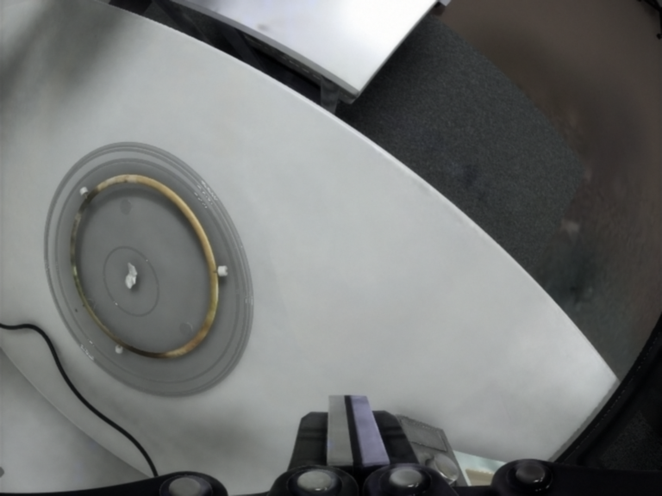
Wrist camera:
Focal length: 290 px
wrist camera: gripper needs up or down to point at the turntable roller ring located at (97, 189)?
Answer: Up.
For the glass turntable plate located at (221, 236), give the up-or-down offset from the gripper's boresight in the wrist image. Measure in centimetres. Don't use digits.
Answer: Up eight centimetres.
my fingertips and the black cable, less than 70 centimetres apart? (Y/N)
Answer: Y.
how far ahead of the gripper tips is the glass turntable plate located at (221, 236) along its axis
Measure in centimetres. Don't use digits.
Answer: Thirteen centimetres.
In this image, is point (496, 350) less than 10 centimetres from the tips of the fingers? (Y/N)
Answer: N.
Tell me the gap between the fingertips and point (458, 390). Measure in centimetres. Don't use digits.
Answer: Twenty-six centimetres.
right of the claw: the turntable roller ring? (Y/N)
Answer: N.
